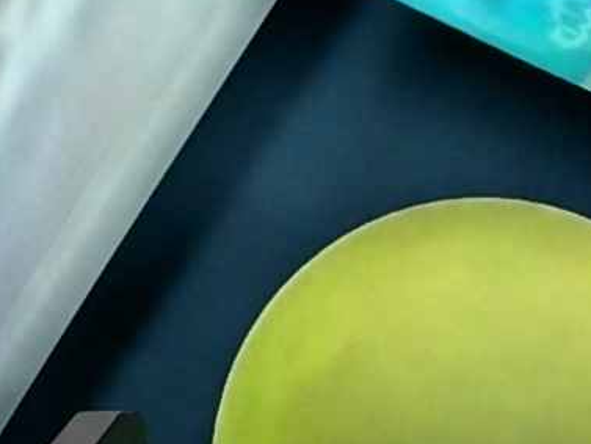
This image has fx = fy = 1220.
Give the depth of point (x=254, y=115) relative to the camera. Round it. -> 18 centimetres
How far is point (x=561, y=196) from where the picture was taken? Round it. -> 18 centimetres
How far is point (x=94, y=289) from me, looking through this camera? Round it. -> 19 centimetres
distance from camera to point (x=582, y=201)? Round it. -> 18 centimetres
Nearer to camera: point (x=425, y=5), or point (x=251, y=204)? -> point (x=425, y=5)
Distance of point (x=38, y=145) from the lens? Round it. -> 15 centimetres
